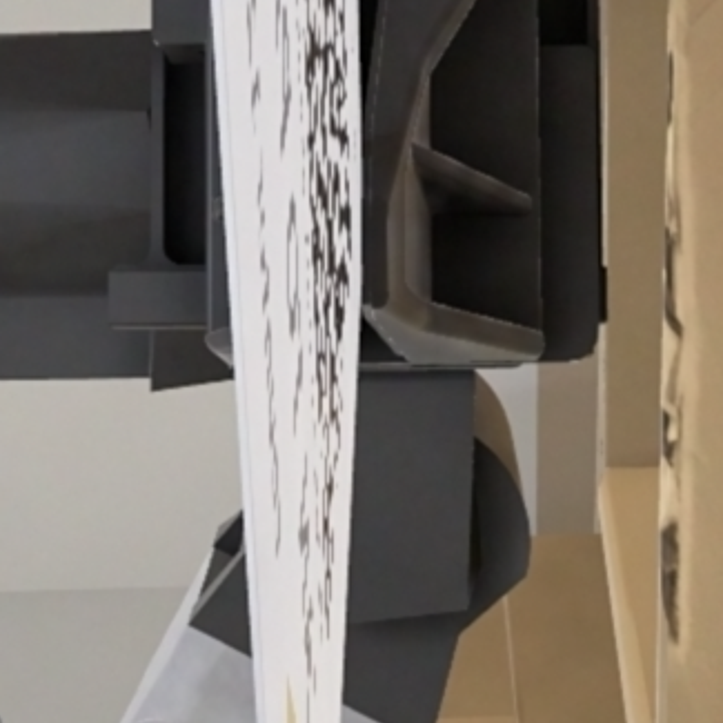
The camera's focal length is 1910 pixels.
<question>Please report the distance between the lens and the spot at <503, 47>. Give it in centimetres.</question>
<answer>29.6</answer>
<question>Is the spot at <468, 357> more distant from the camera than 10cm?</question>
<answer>yes</answer>
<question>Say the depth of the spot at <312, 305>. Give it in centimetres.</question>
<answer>12.4</answer>
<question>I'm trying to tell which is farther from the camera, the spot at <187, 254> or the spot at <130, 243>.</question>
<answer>spot at <130, 243></answer>
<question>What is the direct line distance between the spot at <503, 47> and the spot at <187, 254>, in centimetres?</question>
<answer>6.4</answer>
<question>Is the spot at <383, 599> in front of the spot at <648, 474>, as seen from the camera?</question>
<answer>yes</answer>
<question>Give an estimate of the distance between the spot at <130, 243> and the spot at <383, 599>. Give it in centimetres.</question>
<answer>8.8</answer>
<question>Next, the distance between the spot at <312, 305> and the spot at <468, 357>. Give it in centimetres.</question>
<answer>16.4</answer>
